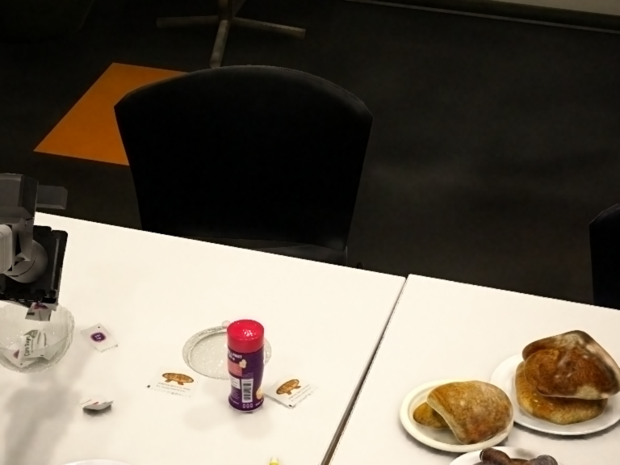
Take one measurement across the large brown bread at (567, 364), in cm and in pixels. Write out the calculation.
Actual size ≈ 12.3 cm
Edge pixels: (524, 364), (617, 364)
Apparent size = 617 - 524 = 93 px
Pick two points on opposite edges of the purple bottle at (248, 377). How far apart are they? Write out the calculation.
Actual size ≈ 4.4 cm
Edge pixels: (229, 377), (262, 377)
Apparent size = 262 - 229 = 33 px
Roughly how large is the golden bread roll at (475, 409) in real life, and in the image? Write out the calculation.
Actual size ≈ 8.8 cm
Edge pixels: (452, 381), (496, 434)
Apparent size = √((496 - 452)² + (434 - 381)²) = 69 px
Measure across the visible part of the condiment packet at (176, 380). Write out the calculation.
Actual size ≈ 6.1 cm
Edge pixels: (154, 376), (196, 385)
Apparent size = √((196 - 154)² + (385 - 376)²) = 43 px
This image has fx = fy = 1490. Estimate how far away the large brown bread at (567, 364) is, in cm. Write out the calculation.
Distance from the camera = focal length · actual size / apparent size = 1490 · 12.3 / 93 = 197.1 cm
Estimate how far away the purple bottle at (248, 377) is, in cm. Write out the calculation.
Distance from the camera = focal length · actual size / apparent size = 1490 · 4.4 / 33 = 198.7 cm
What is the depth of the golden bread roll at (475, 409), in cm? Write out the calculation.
Distance from the camera = focal length · actual size / apparent size = 1490 · 8.8 / 69 = 190.0 cm
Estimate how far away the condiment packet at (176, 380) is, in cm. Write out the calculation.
Distance from the camera = focal length · actual size / apparent size = 1490 · 6.1 / 43 = 211.4 cm
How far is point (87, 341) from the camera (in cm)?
213.2
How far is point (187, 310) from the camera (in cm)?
220.2
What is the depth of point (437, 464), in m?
1.911
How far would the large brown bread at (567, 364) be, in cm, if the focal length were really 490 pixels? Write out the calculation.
Distance from the camera = focal length · actual size / apparent size = 490 · 12.3 / 93 = 64.8 cm
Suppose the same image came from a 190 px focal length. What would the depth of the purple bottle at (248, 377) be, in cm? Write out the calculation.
Distance from the camera = focal length · actual size / apparent size = 190 · 4.4 / 33 = 25.3 cm
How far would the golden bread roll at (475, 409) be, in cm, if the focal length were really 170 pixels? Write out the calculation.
Distance from the camera = focal length · actual size / apparent size = 170 · 8.8 / 69 = 21.7 cm
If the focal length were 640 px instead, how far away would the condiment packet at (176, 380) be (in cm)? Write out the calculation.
Distance from the camera = focal length · actual size / apparent size = 640 · 6.1 / 43 = 90.8 cm
